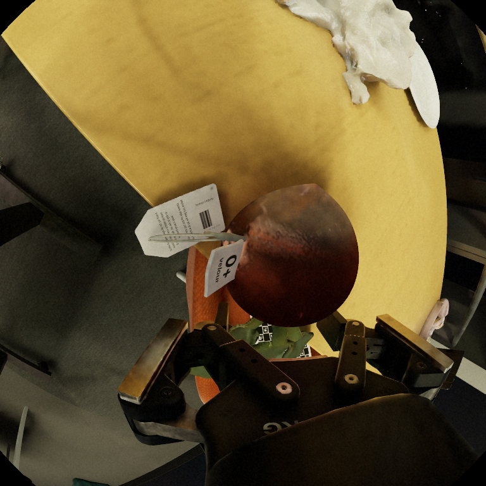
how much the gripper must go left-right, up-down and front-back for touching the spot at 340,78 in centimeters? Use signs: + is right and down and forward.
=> [6.5, -20.4, 0.7]
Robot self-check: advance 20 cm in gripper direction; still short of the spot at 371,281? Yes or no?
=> no
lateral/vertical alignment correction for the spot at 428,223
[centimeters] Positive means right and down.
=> [33.6, -6.9]
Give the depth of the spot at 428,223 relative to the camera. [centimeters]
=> 31.5
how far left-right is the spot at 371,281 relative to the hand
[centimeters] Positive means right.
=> 14.3
